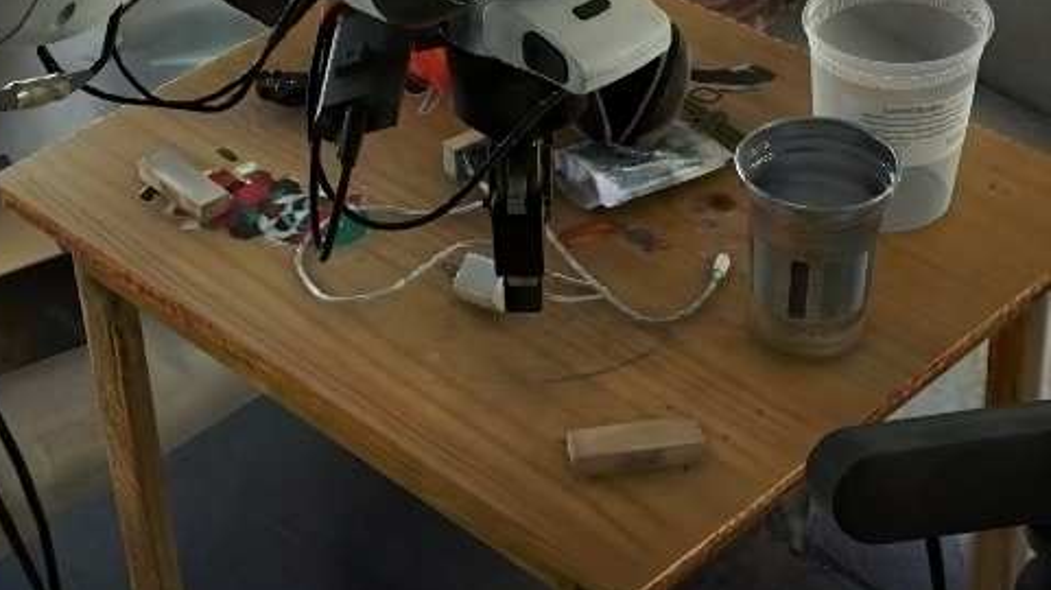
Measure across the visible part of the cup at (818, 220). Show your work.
Physical span ≈ 14.7 cm
Edge pixels: (818, 115), (818, 358)
Apparent span = 358 − 115 = 243 px
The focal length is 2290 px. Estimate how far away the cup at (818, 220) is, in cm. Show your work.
Distance = focal length × physical span / apparent span = 2290 × 14.7 / 243 = 138.5 cm
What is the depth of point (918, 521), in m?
0.703
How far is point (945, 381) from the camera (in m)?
2.247
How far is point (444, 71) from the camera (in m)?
1.640
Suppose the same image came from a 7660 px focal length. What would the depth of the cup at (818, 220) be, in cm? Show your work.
Distance = focal length × physical span / apparent span = 7660 × 14.7 / 243 = 463.4 cm
